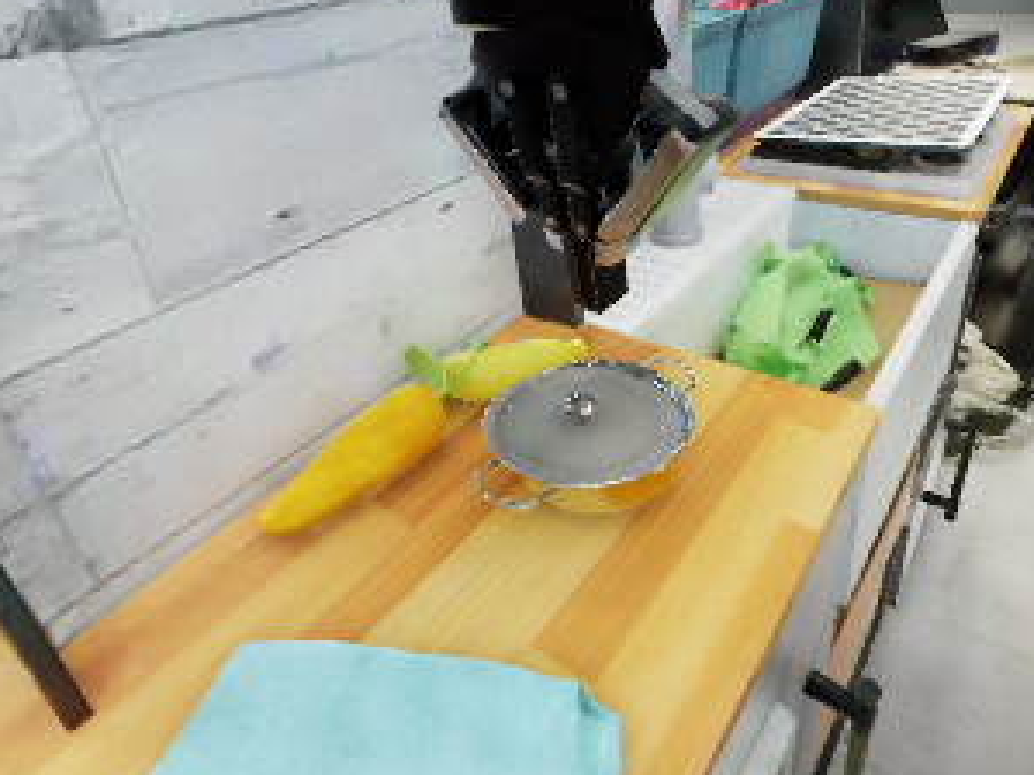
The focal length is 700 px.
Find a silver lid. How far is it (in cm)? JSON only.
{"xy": [579, 430], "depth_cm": 34.3}
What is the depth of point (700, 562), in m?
0.307
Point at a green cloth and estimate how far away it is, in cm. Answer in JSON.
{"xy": [786, 330], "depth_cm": 58.4}
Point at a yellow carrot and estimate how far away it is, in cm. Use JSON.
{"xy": [340, 482], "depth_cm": 34.5}
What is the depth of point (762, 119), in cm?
90.9
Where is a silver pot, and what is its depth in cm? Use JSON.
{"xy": [565, 496], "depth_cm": 32.7}
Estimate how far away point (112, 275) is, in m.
0.290
